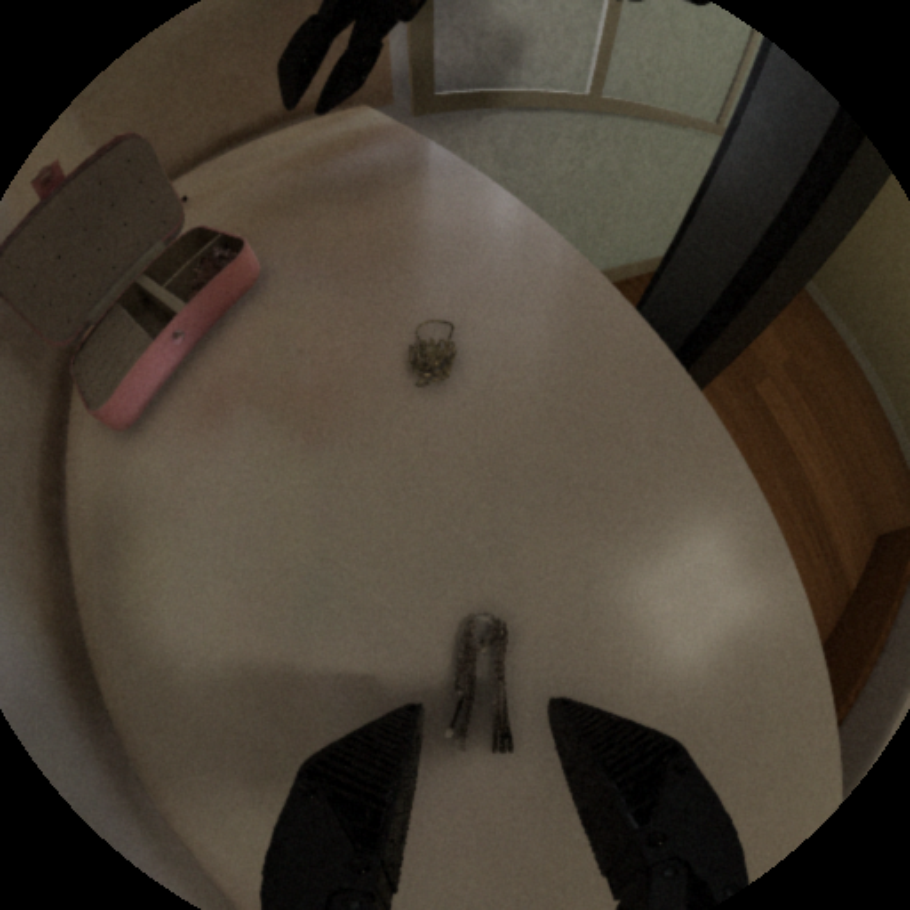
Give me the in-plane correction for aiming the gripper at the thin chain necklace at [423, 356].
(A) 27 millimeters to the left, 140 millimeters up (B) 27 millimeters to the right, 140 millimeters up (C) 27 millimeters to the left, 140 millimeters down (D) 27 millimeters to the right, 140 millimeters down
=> A
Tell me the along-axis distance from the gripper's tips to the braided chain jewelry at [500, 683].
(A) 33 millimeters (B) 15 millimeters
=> B
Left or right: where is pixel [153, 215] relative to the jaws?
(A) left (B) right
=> A
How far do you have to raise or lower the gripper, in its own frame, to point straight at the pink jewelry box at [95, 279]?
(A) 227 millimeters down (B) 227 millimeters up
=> B
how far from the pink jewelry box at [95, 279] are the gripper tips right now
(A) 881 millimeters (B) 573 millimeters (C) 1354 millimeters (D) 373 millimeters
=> D
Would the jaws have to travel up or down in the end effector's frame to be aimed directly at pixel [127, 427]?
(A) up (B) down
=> A
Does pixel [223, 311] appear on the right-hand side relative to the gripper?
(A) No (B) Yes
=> A
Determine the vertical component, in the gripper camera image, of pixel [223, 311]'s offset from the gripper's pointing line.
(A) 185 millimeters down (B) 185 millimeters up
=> B
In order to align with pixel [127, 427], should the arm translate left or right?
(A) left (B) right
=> A
